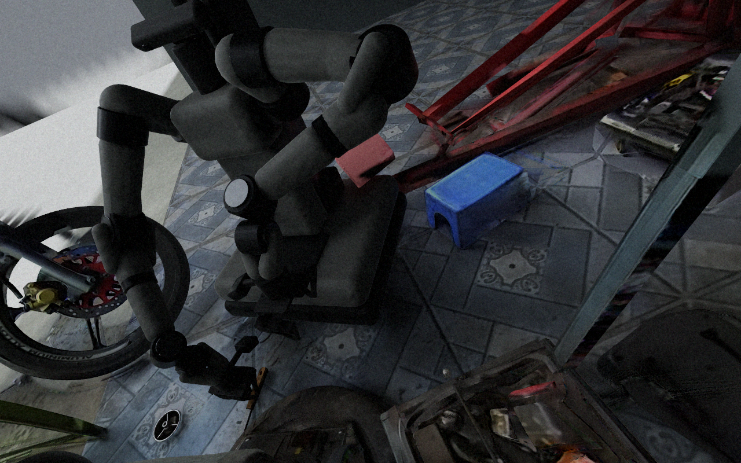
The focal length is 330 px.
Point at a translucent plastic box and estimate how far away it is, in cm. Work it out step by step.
Pixel: (552, 433)
Opposite edges: (532, 443), (557, 415)
Apparent size = √((557 − 532)² + (443 − 415)²) = 38 px
Actual size ≈ 5.1 cm
Depth = focal length × actual size ÷ apparent size = 330 × 5.1 ÷ 38 = 44.3 cm
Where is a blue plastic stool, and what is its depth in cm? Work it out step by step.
Pixel: (473, 212)
Opposite edges: (433, 226), (520, 166)
Apparent size = √((520 − 433)² + (226 − 166)²) = 106 px
Actual size ≈ 31.0 cm
Depth = focal length × actual size ÷ apparent size = 330 × 31.0 ÷ 106 = 96.5 cm
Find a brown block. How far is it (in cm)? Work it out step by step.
Pixel: (428, 434)
Opposite edges: (420, 454), (446, 442)
Apparent size = √((446 − 420)² + (454 − 442)²) = 29 px
Actual size ≈ 4.1 cm
Depth = focal length × actual size ÷ apparent size = 330 × 4.1 ÷ 29 = 46.7 cm
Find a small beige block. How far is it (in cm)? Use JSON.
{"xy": [501, 422], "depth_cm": 48.2}
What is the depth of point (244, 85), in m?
0.57
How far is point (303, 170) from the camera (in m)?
0.48
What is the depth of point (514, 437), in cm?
46.1
